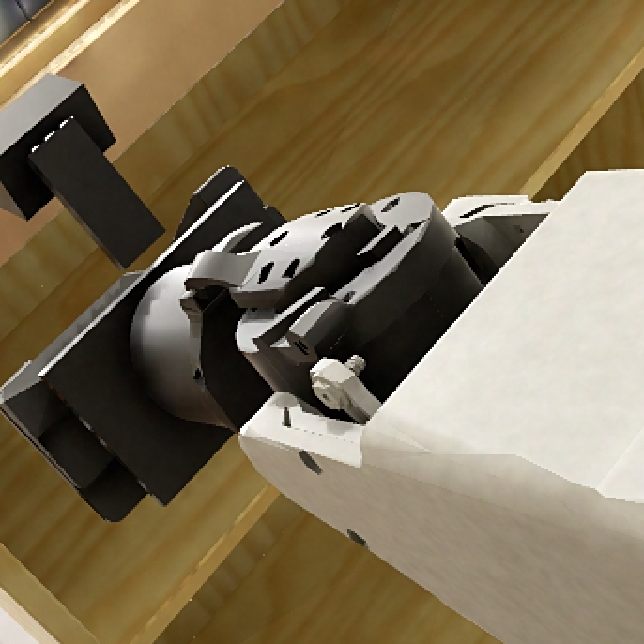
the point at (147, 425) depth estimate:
37.9 centimetres.
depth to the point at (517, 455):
18.8 centimetres.
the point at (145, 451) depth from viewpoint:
37.8 centimetres.
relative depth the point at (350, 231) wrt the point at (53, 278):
-77.5 centimetres.
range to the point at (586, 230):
23.1 centimetres.
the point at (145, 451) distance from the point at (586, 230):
19.9 centimetres.
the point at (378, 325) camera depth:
25.2 centimetres.
